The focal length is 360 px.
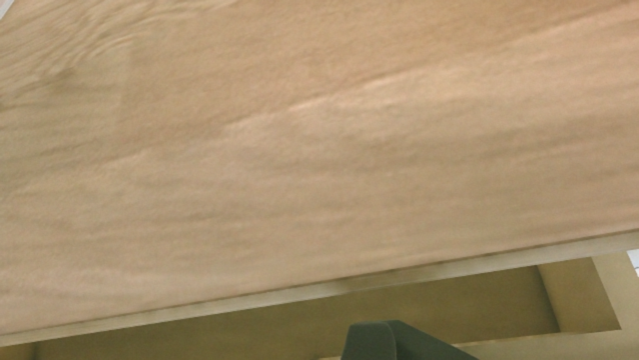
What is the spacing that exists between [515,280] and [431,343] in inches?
5.96

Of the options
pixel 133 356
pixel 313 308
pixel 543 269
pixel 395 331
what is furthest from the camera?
pixel 133 356

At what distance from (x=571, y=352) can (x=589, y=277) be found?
0.110 feet

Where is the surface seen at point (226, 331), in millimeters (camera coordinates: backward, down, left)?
(-281, 116, 72)

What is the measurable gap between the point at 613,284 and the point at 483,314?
100 millimetres

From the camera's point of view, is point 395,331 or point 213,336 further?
point 213,336

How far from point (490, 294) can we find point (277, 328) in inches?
5.86

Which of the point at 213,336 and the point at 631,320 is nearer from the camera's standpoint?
the point at 631,320

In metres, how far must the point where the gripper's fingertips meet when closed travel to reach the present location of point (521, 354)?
0.057

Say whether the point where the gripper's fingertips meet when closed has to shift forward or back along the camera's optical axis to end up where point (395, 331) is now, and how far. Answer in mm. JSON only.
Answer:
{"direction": "back", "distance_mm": 20}

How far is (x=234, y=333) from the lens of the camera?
278 mm

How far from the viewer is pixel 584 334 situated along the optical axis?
13.5cm

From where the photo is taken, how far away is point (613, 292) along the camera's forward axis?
0.450ft

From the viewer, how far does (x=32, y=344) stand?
0.336 m

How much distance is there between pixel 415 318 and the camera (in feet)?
0.786

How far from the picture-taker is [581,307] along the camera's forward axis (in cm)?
16.8

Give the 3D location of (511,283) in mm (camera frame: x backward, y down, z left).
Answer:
(-229, 65, -121)

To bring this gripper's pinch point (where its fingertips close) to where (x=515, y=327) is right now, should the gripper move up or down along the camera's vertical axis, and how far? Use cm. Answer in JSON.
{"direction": "down", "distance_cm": 2.7}

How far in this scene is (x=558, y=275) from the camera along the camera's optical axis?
191 millimetres

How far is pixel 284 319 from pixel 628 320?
201 mm

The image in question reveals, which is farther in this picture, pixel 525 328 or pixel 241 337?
pixel 241 337

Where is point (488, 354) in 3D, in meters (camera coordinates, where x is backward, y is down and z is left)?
(-0.143, 0.068, -0.066)

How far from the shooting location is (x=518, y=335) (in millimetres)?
218

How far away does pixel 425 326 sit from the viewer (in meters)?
0.236

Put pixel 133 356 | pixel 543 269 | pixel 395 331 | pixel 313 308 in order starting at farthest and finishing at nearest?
pixel 133 356 > pixel 313 308 > pixel 543 269 > pixel 395 331

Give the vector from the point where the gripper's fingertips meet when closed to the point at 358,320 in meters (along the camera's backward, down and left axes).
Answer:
(-0.112, 0.035, -0.006)

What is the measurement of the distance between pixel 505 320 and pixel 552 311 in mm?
27
